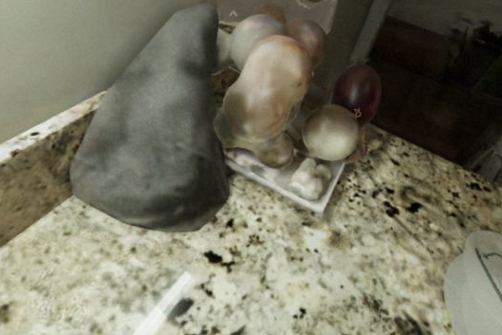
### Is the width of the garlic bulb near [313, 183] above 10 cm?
nope

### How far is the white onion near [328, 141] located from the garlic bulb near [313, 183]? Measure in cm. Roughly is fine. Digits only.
6

